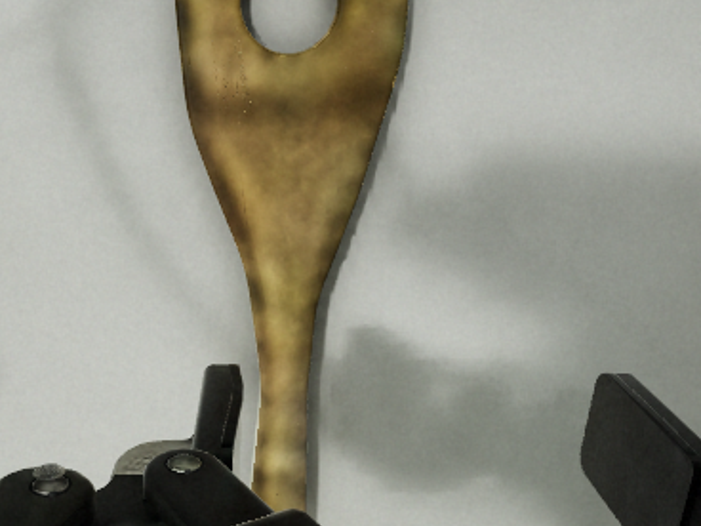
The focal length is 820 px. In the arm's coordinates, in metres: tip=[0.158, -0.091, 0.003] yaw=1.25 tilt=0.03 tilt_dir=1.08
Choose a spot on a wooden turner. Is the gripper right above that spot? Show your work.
Wooden turner: at (317, 100)
Going straight down, the gripper lands at: (354, 275)
Error right in the picture ≈ -0.015 m
Error up in the picture ≈ 0.051 m
Picture right, in the arm's axes = (cos(yaw), sin(yaw)) = (cos(1.25), sin(1.25)) = (0.315, 0.949)
Picture up, in the arm's axes = (-sin(yaw), cos(yaw)) = (-0.949, 0.315)
Move = error right * picture right + error up * picture up = -0.015 * (0.315, 0.949) + 0.051 * (-0.949, 0.315) = (-0.053, 0.002) m
Target = tip + move = (0.158, -0.091) + (-0.053, 0.002) = (0.105, -0.089) m
Distance to move = sqrt((-0.053)^2 + 0.002^2) = 0.053 m
Lined up (within 0.02 m)? 0.053 >= 0.02, so no
